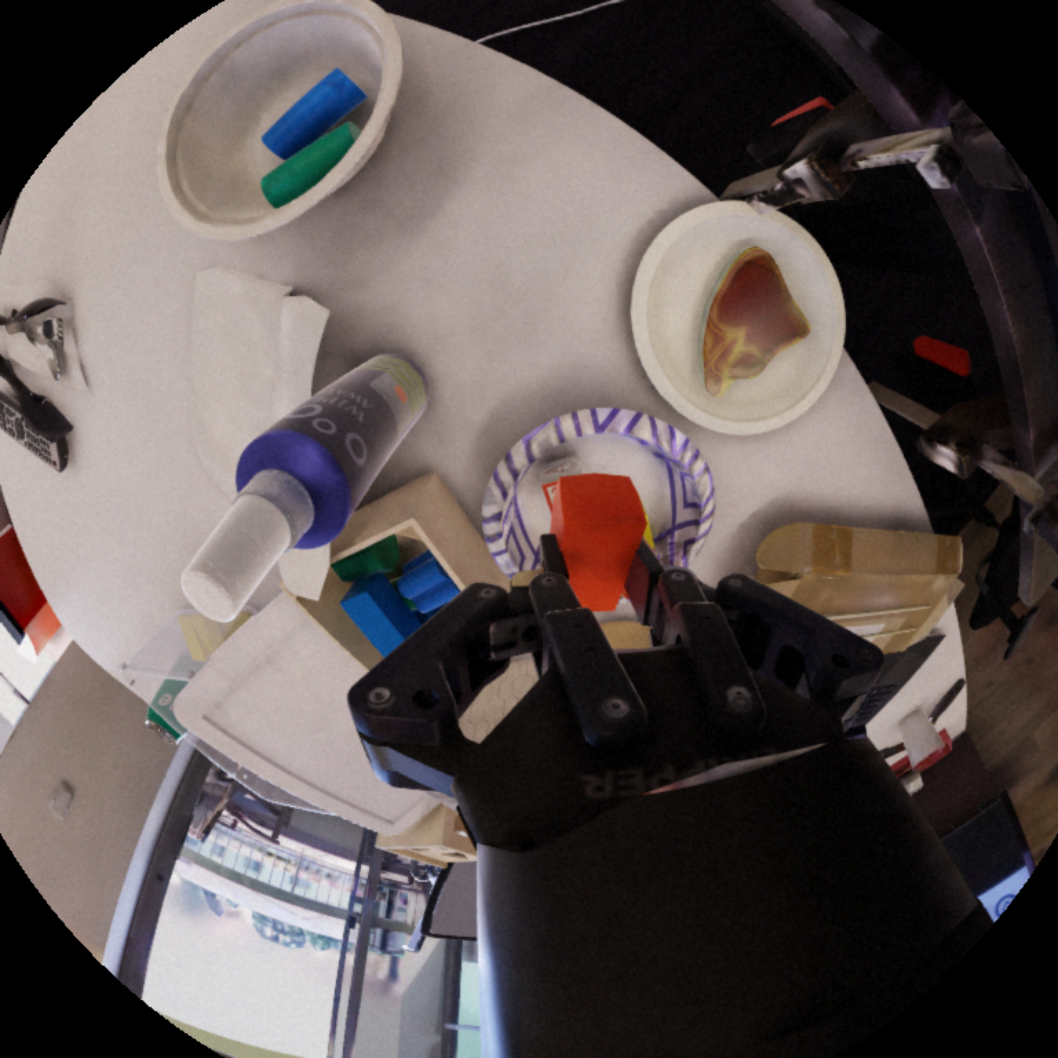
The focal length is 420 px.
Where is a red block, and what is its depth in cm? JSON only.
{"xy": [584, 513], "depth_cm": 14.1}
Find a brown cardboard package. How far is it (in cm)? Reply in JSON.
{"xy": [890, 568], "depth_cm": 27.4}
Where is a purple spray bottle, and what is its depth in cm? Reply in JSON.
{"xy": [289, 470], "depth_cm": 12.8}
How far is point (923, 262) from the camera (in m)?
0.16
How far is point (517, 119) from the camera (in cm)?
15.6
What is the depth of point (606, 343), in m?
0.23
